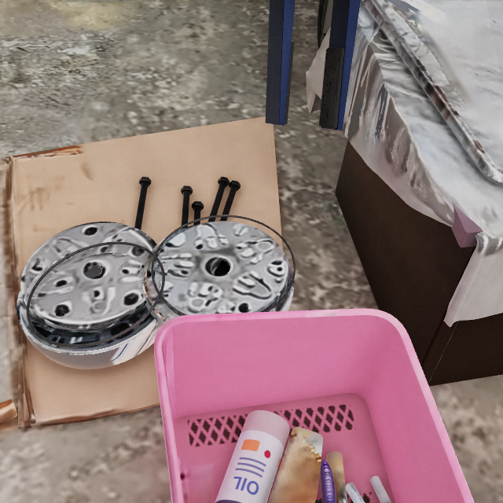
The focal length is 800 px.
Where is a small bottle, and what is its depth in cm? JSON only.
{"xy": [262, 454], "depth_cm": 65.3}
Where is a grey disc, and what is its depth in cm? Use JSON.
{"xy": [75, 310], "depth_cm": 70.0}
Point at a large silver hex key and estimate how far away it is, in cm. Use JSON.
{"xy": [418, 71], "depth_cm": 66.6}
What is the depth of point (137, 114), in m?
0.95
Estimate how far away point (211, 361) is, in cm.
66.3
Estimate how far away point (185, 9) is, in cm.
111.4
